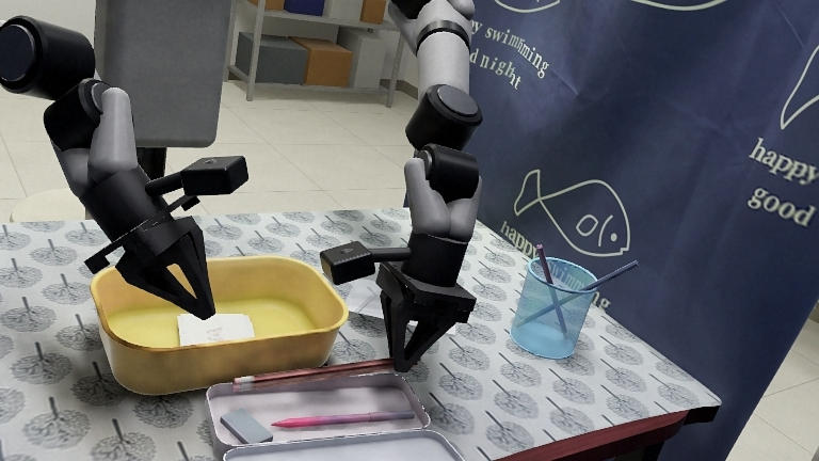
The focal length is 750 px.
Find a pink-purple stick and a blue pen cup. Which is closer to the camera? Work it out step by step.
Pink-purple stick: pixel (363, 417), depth ≈ 71.9 cm
Blue pen cup: pixel (541, 315), depth ≈ 89.8 cm
Depths: 71.9 < 89.8
Closer to the camera: pink-purple stick
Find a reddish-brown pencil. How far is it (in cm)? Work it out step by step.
Location: (344, 366)
Endpoints: (234, 381), (393, 360)
Size in pixels = √((393 − 234)² + (381 − 360)²) = 160 px
Real size ≈ 15.6 cm
Depth = focal length × real size / size in pixels = 750 × 15.6 / 160 = 73.1 cm
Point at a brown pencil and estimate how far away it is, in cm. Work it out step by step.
Location: (240, 386)
Endpoints: (232, 388), (393, 367)
Size in pixels = √((393 − 232)² + (388 − 367)²) = 162 px
Real size ≈ 15.9 cm
Depth = focal length × real size / size in pixels = 750 × 15.9 / 162 = 73.6 cm
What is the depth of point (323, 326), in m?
0.830
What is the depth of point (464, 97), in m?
0.758
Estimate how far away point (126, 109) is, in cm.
63.1
